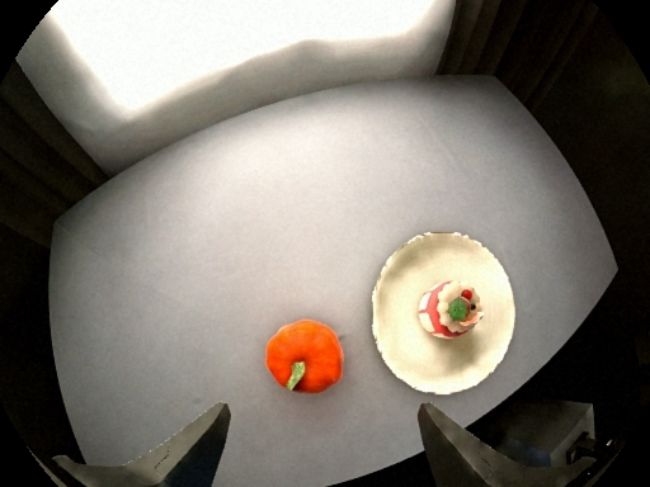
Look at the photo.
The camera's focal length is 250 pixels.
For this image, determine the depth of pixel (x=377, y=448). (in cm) Approximately 22.2 cm
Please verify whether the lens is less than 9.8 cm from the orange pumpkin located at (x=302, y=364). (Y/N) N
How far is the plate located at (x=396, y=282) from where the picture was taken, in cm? Approximately 28.9 cm
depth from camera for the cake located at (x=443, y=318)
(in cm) Approximately 22.7 cm
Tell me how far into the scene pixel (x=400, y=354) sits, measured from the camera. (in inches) Approximately 10.2 in
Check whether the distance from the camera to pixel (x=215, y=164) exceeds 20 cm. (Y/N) Y
